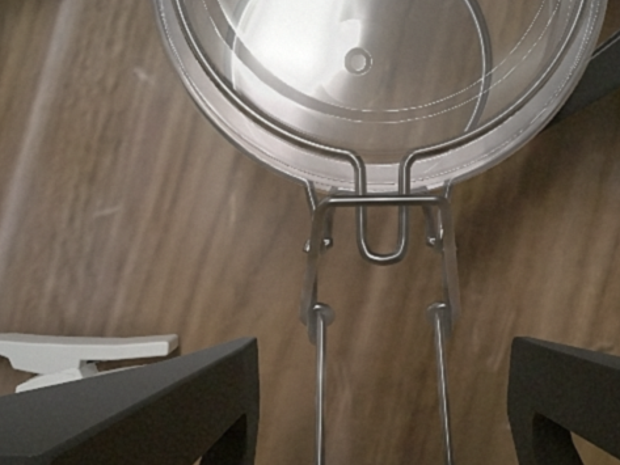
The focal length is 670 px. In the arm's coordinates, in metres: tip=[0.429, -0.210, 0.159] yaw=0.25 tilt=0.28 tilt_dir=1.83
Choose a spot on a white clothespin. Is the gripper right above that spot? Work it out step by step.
White clothespin: at (70, 356)
Going straight down, the gripper lands at: (367, 307)
Offset right in the image ≈ -0.080 m
Offset up in the image ≈ -0.011 m
Image right, in the arm's axes = (cos(yaw), sin(yaw)) = (cos(0.25), sin(0.25)) = (0.969, 0.247)
Image up, in the arm's axes = (-sin(yaw), cos(yaw)) = (-0.247, 0.969)
Move = offset right × image right + offset up × image up = -0.080 × (0.969, 0.247) + (-0.011) × (-0.247, 0.969) = (-0.075, -0.030) m
Goal = tip + move = (0.429, -0.210) + (-0.075, -0.030) = (0.354, -0.240) m
Length of the move = √((-0.075)² + (-0.030)²) = 0.081 m
Lined up (within 0.02 m)? 0.081 ≥ 0.02, so no
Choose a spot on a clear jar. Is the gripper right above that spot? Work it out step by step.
Clear jar: at (483, 37)
Going straight down, the gripper lands at: (367, 307)
Offset right in the image ≈ 0.015 m
Offset up in the image ≈ 0.055 m
Image right, in the arm's axes = (cos(yaw), sin(yaw)) = (cos(0.25), sin(0.25)) = (0.969, 0.247)
Image up, in the arm's axes = (-sin(yaw), cos(yaw)) = (-0.247, 0.969)
Move = offset right × image right + offset up × image up = 0.015 × (0.969, 0.247) + 0.055 × (-0.247, 0.969) = (0.001, 0.057) m
Goal = tip + move = (0.429, -0.210) + (0.001, 0.057) = (0.430, -0.153) m
Length of the move = √(0.001² + 0.057²) = 0.057 m
Lined up (within 0.02 m)? 0.057 ≥ 0.02, so no
